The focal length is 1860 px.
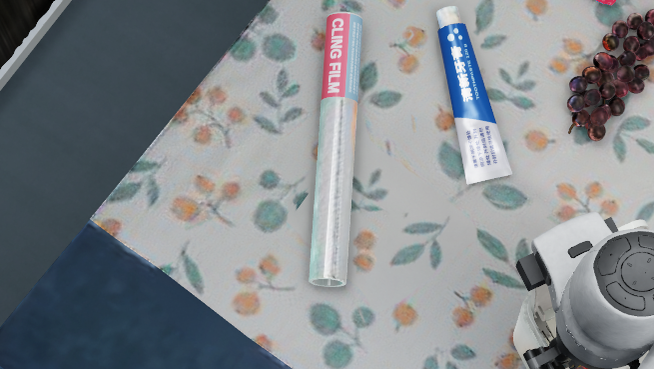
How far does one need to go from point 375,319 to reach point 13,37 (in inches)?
37.11

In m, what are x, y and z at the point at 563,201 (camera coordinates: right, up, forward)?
(0.252, -0.018, 1.981)

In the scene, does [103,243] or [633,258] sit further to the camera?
[103,243]

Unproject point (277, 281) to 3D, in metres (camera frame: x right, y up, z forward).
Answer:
(-0.053, -0.102, 1.961)

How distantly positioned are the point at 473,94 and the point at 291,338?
1.068ft

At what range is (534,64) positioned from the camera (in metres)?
2.024

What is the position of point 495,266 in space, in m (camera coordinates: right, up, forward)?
(0.178, -0.086, 1.962)

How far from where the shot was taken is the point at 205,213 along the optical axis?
6.507 ft

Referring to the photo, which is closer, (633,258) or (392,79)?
(633,258)

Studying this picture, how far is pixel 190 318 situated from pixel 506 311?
33.2 centimetres

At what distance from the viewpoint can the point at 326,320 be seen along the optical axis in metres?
1.949

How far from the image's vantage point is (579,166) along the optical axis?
6.533 ft

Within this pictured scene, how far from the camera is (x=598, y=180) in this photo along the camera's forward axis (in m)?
1.987

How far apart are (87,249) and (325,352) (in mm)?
276

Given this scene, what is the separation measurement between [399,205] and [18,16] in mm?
867

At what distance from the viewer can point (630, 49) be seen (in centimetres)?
200.1

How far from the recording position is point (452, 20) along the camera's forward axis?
200.8 centimetres

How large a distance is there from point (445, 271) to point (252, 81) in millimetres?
297

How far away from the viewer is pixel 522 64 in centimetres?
202.5

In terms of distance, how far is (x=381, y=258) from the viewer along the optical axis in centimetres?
196.6

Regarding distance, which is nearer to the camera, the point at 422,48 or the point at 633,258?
the point at 633,258
